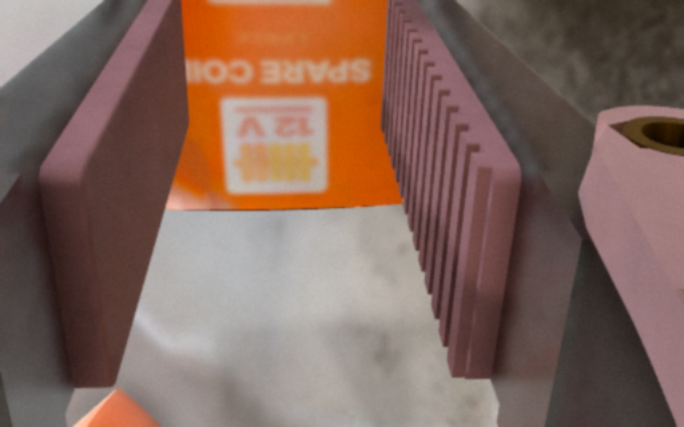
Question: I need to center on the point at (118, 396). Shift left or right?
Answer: Easy: left.

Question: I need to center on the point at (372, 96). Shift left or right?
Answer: Easy: right.

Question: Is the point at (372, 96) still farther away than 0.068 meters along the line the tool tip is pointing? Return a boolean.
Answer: False

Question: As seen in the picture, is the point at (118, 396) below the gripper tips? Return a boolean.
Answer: True.

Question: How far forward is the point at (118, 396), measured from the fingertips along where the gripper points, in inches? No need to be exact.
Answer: 2 inches in the pointing direction.

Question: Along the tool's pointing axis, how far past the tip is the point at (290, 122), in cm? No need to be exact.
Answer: 3 centimeters from the fingertips.

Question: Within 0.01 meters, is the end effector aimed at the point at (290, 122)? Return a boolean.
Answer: False

